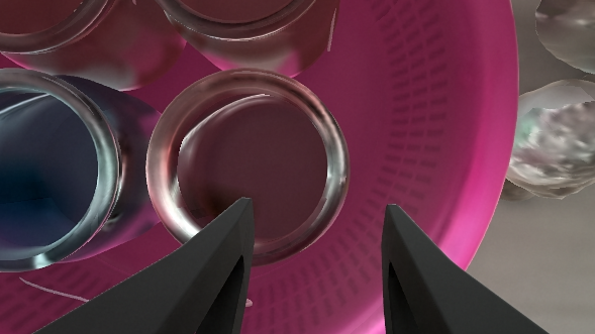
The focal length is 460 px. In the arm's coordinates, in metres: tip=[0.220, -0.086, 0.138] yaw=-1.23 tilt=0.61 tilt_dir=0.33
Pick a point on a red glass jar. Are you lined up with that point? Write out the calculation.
Red glass jar: at (188, 178)
Going straight down, the gripper lands at: (320, 202)
Gap right in the image: about -0.065 m
Gap up in the image: about 0.005 m
Image right, in the arm's axes = (cos(yaw), sin(yaw)) = (cos(-1.23), sin(-1.23)) = (0.334, -0.942)
Image up, in the arm's axes = (-sin(yaw), cos(yaw)) = (0.942, 0.334)
Move = gap right * image right + gap up * image up = -0.065 * (0.334, -0.942) + 0.005 * (0.942, 0.334) = (-0.017, 0.063) m
New position = tip + move = (0.220, -0.086) + (-0.017, 0.063) = (0.203, -0.023) m
Distance to move = sqrt((-0.017)^2 + 0.063^2) = 0.065 m
Lined up (within 0.02 m)? 0.065 >= 0.02, so no
